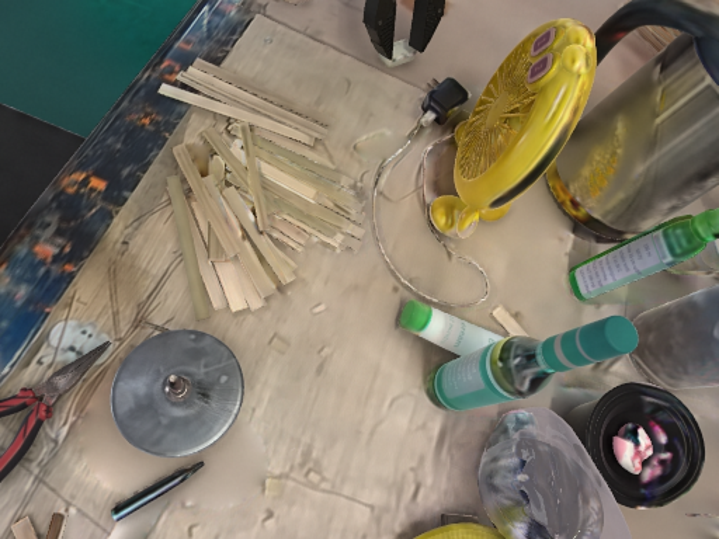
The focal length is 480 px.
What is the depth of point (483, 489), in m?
0.405
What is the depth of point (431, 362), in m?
0.504
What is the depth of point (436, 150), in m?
0.611
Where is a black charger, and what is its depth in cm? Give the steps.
Position in the image: (440, 101)
Opposite edges: (428, 91), (453, 116)
Span in the image = √((453 − 428)² + (116 − 91)²) = 35 px
Actual span ≈ 4.5 cm
Depth = focal length × actual span / span in the image = 480 × 4.5 / 35 = 61.7 cm
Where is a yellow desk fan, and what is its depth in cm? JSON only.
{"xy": [499, 174], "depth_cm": 45.0}
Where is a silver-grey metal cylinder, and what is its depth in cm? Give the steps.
Position in the image: (145, 367)
Opposite edges: (111, 393), (243, 393)
Span in the image = 243 − 111 = 132 px
Actual span ≈ 10.0 cm
Depth = focal length × actual span / span in the image = 480 × 10.0 / 132 = 36.4 cm
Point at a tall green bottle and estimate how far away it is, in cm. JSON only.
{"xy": [457, 382], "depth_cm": 43.7}
